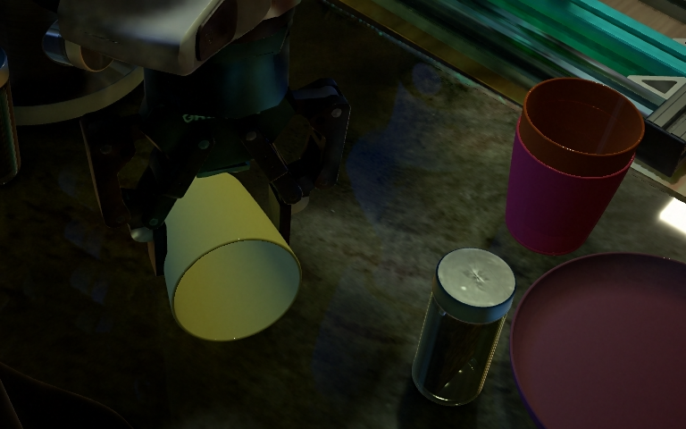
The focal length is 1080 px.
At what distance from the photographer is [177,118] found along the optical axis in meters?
0.551

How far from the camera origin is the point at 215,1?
1.494 feet

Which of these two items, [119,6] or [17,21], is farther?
[17,21]

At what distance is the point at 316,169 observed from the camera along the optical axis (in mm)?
612

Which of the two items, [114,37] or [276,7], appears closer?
[114,37]

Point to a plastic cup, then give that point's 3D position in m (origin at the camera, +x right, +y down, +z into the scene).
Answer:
(576, 133), at (0.156, -0.054, 0.722)

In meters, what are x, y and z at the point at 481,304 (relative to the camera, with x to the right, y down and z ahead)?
(0.073, 0.047, 0.568)

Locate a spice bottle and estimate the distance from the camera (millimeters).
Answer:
(445, 372), 608 millimeters

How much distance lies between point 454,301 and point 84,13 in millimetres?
242

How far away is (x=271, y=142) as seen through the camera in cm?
58.4

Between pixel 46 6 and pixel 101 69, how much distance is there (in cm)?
22.1

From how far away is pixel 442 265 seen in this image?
0.585 metres

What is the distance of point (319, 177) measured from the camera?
608 mm

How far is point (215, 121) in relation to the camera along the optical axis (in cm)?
56.0

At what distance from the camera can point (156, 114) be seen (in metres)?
0.546

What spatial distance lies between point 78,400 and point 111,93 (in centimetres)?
27.7

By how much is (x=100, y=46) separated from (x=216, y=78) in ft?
0.242

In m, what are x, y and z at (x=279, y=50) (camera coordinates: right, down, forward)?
(-0.031, -0.079, 0.522)

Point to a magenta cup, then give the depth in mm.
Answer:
(573, 208), 680 mm

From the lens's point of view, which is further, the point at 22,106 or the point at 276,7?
the point at 22,106
